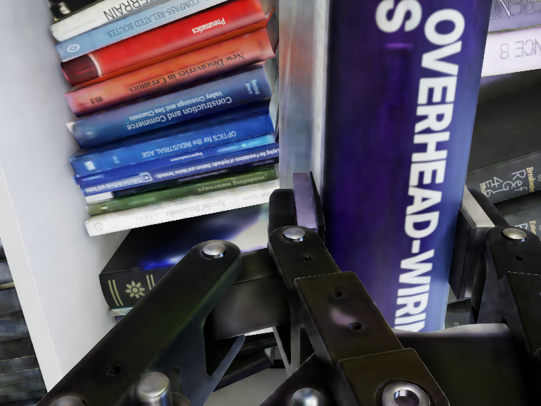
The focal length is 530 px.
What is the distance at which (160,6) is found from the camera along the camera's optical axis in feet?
1.75

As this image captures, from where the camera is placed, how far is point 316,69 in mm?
142

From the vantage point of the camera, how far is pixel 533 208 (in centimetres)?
50.1

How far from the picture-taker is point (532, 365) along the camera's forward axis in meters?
0.08

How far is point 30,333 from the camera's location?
1.776 ft

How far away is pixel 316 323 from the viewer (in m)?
0.09

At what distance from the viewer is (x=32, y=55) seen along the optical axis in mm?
520

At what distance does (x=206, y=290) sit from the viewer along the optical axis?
0.10m

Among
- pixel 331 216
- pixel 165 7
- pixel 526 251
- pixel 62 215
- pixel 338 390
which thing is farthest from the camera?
pixel 62 215

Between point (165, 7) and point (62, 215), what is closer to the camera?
point (165, 7)

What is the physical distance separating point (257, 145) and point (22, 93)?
0.765 feet

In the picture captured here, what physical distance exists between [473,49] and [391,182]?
0.115 ft

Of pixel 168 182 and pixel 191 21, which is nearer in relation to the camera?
pixel 191 21

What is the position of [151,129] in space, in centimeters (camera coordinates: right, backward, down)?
(-13.1, -58.4, -8.1)

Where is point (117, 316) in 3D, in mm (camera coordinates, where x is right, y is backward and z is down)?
(-201, -698, 149)

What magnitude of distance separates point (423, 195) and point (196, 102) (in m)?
0.46

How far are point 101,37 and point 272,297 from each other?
0.50 meters

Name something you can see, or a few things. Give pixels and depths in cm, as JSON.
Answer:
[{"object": "red book", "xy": [172, 37], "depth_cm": 54.6}, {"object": "white book", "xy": [205, 201], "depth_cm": 59.5}]
